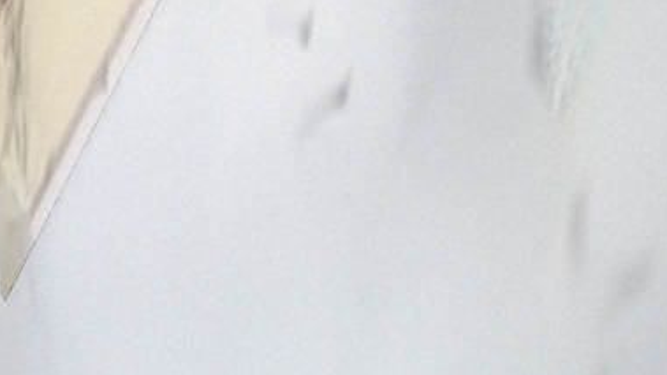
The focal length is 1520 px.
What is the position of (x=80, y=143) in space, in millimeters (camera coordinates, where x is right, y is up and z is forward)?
(-132, 23, 805)

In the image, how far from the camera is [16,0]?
0.949 metres

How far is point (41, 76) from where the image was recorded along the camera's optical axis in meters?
0.881

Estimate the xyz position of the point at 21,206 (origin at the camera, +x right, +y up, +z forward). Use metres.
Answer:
(-0.177, -0.011, 0.878)

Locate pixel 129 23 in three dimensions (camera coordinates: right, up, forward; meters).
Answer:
(-0.101, 0.081, 0.763)

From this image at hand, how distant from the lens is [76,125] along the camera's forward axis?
0.812 meters

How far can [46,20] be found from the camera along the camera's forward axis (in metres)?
0.888

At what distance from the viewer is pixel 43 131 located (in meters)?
0.863

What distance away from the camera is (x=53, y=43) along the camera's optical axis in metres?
0.869

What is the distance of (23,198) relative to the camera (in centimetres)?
87.7

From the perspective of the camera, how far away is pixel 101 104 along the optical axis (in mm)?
784

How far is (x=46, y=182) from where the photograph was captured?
84.4 centimetres
